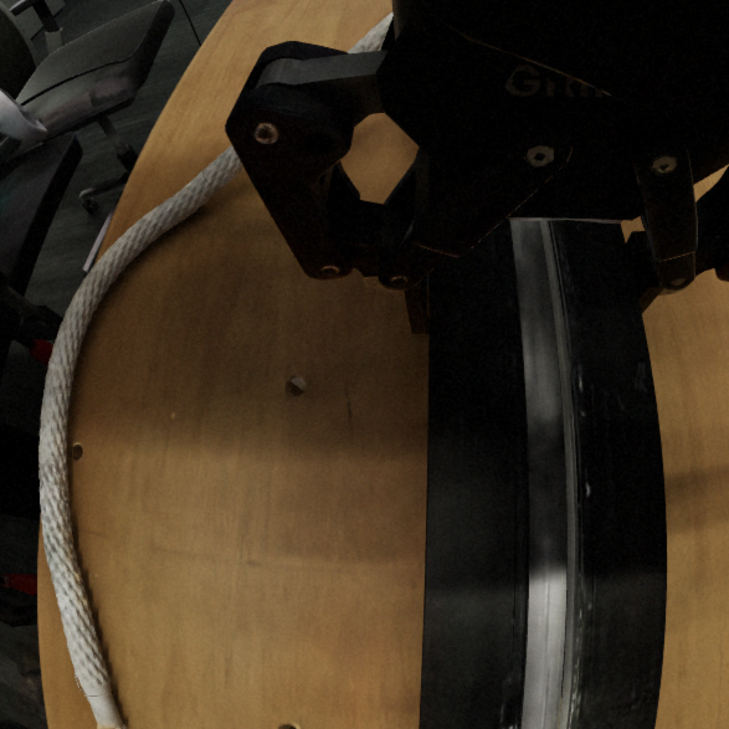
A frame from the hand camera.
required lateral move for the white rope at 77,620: left
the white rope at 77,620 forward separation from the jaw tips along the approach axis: 1.4 centimetres
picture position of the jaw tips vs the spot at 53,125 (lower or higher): lower
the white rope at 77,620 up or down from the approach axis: down
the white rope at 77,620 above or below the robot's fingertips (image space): below
